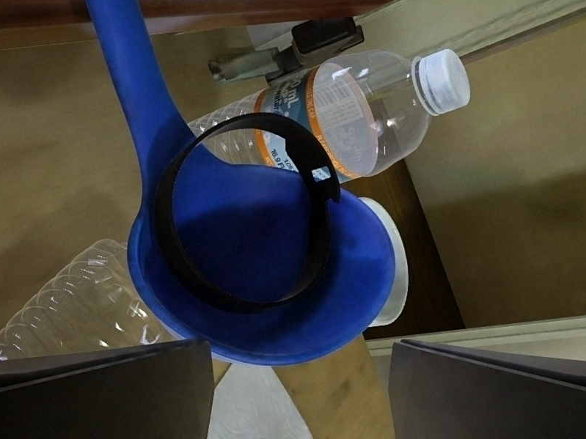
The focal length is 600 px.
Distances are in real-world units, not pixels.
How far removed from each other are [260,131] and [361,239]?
0.130 metres

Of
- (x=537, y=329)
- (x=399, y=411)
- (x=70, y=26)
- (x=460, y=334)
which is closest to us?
(x=399, y=411)

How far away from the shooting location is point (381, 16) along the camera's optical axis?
1.661 m

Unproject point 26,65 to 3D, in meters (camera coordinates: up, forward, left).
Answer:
(0.084, 0.326, 0.146)

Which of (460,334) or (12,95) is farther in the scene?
(460,334)

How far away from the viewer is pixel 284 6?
27.9 cm

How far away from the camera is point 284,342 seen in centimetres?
17.2

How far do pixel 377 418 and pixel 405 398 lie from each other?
464mm

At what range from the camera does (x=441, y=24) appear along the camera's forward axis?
1581 mm

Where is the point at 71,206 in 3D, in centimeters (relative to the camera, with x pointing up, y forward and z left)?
(0.7, 33.0, 12.2)

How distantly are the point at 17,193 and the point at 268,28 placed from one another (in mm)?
1665

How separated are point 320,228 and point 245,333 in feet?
0.142

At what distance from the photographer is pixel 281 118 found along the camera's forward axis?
0.613 ft

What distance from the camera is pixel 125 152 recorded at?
1.204 ft

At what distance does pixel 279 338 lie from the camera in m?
0.177

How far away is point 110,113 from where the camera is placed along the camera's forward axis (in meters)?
0.364

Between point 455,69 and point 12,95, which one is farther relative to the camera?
point 12,95
